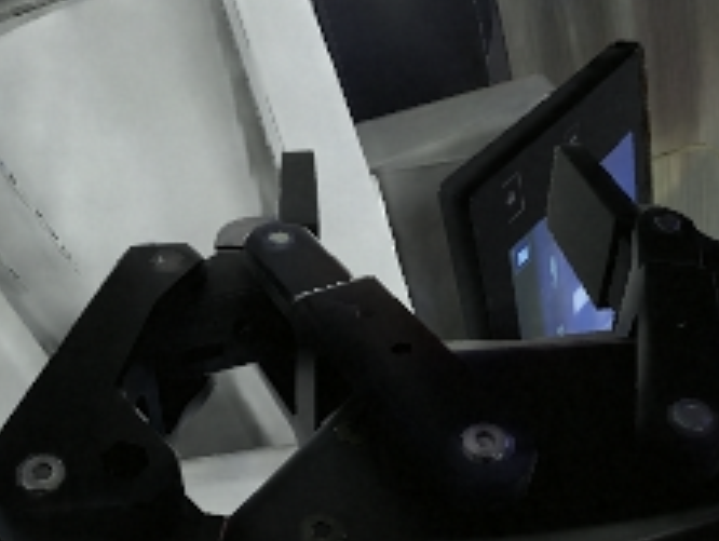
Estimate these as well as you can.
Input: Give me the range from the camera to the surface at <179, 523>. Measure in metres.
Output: 0.082 meters.
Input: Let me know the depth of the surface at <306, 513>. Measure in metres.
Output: 0.078 meters.
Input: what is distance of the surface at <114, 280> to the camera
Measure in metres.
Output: 0.110 meters.
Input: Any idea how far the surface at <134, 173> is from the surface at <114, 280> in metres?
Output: 0.222 meters.
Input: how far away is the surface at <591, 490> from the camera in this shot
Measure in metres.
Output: 0.081 meters.
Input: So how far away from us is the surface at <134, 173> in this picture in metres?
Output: 0.318 meters.
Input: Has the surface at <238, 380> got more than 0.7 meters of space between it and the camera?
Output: No.
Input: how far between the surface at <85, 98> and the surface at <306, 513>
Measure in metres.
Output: 0.258 meters.
